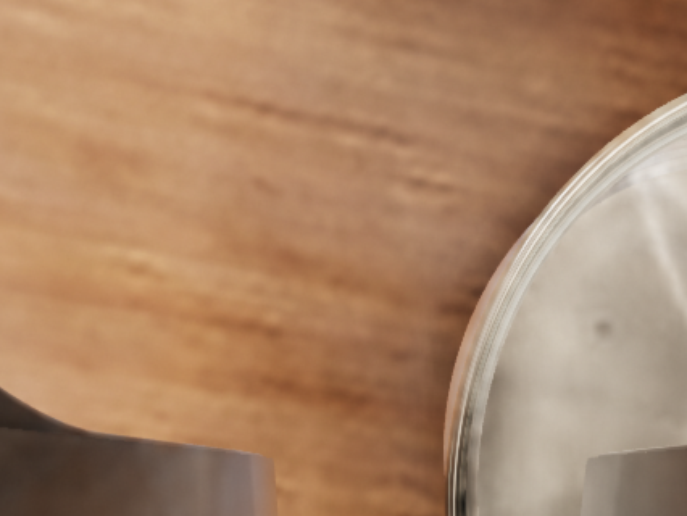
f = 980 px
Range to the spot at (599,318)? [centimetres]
14.0
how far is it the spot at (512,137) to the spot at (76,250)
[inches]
2.5
